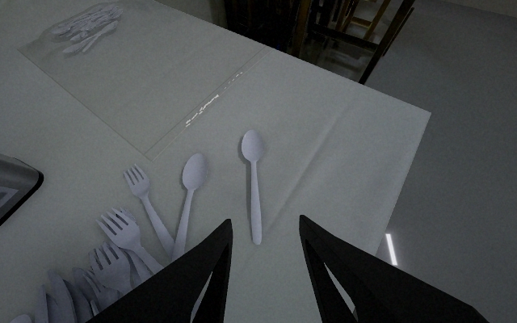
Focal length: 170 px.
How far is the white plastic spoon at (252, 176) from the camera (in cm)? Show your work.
Real size ≈ 14.0 cm
Edge pixels: (252, 130), (252, 234)
Size in pixels = 234 - 130 = 104 px
Depth = focal length × real size / size in pixels = 170 × 14.0 / 104 = 22.9 cm
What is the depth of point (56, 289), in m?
0.171
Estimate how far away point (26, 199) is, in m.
0.215
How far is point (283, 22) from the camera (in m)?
1.247
